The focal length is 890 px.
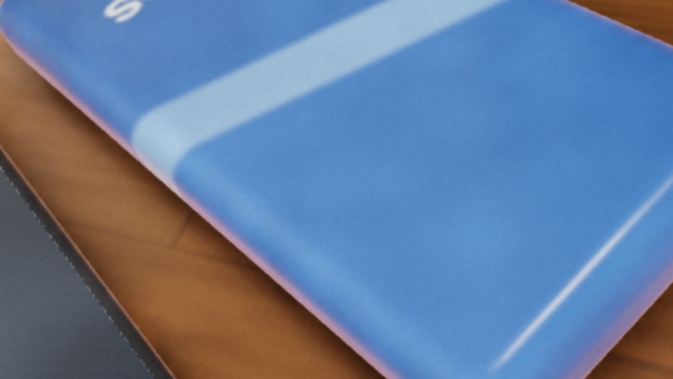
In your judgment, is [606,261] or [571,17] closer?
[606,261]

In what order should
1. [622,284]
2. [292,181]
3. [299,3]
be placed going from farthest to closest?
[299,3] → [292,181] → [622,284]

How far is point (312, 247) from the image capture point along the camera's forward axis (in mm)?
148

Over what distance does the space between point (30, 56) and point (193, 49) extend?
0.05 meters

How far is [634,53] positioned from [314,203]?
2.41 inches

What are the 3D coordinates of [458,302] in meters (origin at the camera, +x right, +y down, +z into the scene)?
(0.018, 0.017, 0.133)

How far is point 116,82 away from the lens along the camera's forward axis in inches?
7.40

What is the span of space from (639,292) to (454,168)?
36 mm

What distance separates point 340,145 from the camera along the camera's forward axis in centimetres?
15.9

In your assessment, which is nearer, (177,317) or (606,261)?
(606,261)

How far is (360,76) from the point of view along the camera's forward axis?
16.9 centimetres

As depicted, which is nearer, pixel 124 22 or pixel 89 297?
pixel 89 297

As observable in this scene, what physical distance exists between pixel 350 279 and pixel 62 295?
0.06 metres

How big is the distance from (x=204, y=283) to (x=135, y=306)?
0.58 inches

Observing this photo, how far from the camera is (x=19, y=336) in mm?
168

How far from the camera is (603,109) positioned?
148mm

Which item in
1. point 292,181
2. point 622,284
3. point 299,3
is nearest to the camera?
point 622,284

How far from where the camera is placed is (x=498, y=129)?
0.498 feet

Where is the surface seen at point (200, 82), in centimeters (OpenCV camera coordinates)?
(-2.7, -2.2, 18.1)

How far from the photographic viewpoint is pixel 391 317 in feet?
0.45

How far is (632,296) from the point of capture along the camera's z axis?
133 mm

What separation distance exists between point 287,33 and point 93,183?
0.06 m

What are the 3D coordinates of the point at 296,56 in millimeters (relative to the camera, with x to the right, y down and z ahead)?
(-8, -26, 177)
